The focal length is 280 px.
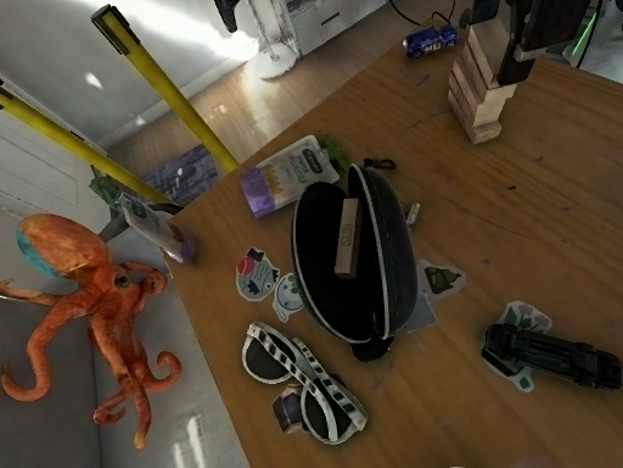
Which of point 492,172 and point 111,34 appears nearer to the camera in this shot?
point 492,172

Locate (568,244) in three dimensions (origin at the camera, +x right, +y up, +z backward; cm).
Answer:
(21.8, -0.9, -23.5)

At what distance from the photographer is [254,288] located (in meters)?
0.303

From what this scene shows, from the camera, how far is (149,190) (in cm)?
140.6

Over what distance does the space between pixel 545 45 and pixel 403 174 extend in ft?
0.489

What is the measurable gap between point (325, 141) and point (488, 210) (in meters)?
0.196

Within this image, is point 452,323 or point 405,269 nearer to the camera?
point 405,269

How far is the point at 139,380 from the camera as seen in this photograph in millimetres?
765

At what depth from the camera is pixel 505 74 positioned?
227 millimetres

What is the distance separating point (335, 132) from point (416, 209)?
0.514 feet

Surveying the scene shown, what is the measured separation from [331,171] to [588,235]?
242 mm

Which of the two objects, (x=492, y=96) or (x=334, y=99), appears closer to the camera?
(x=492, y=96)

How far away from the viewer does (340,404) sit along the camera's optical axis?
0.732 ft

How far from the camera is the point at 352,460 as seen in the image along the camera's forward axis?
21.6 centimetres

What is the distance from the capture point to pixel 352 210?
0.879 feet

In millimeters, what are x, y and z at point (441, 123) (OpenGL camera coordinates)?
(151, 128, -324)

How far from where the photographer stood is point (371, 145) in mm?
339
